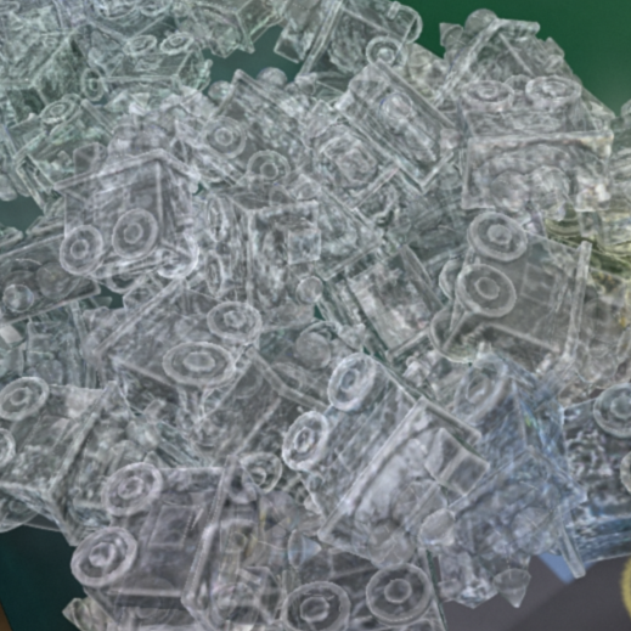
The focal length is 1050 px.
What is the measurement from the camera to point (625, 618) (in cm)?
34.5

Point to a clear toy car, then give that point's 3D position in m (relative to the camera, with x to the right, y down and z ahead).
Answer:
(169, 359), at (-0.054, 0.016, 0.391)

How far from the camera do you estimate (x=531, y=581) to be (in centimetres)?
36.3

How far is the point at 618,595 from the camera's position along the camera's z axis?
35.1 centimetres

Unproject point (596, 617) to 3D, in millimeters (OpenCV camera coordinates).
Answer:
(93, 100, 348)

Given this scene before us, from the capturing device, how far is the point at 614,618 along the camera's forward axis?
0.346 meters

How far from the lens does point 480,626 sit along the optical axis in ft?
1.171

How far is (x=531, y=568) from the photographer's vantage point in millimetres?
367

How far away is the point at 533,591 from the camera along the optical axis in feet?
1.183

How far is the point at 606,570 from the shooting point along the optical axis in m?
0.358
